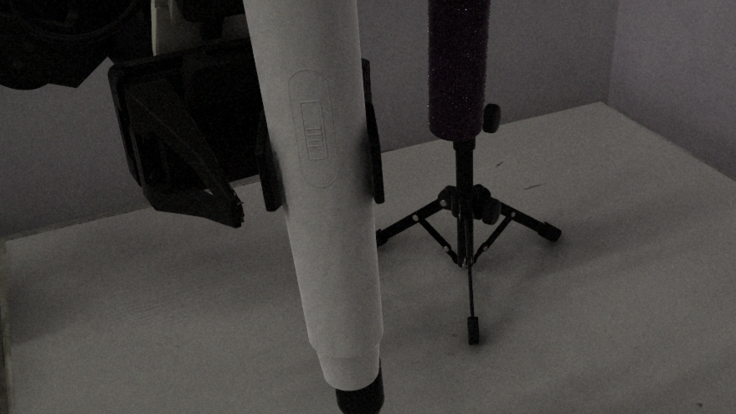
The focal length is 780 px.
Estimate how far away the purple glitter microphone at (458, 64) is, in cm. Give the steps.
True size: about 3.7 cm
Edges: (428, 64), (486, 64)
Size in the image = 486 - 428 = 58 px
Depth = focal length * true size / size in the image = 780 * 3.7 / 58 = 49.8 cm
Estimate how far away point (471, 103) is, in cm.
51.3
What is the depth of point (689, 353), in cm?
60.2
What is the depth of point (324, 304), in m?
0.300
